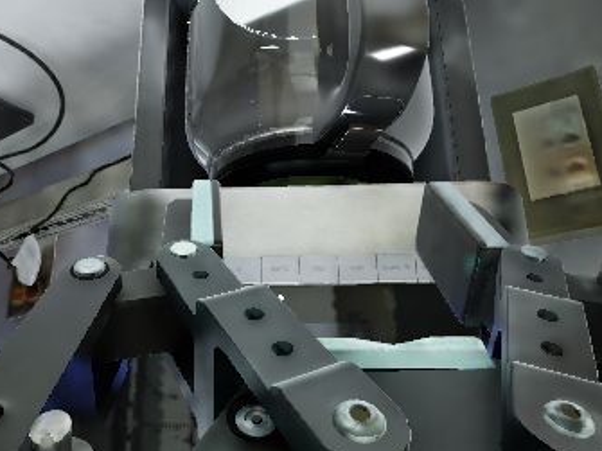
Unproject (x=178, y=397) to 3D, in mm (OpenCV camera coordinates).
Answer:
(-50, 69, 236)

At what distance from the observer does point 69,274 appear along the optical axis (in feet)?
0.358

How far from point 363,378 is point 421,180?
0.324 meters

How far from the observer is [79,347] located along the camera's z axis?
92 mm

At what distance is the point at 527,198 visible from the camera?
0.457 m

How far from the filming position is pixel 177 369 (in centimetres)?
11.7

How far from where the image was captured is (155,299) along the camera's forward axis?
0.366ft

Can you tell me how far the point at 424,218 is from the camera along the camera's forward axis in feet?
0.546

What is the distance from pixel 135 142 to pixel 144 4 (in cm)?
9.9

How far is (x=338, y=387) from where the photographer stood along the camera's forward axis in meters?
0.077

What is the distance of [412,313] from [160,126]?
7.14 inches

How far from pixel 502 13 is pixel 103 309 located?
531 mm

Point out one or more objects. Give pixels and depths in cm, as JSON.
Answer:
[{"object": "glass coffee pot", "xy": [288, 20], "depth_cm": 30.0}]

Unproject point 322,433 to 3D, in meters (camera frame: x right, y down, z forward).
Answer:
(0.002, 0.024, 0.070)

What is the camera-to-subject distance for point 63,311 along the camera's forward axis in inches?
3.88
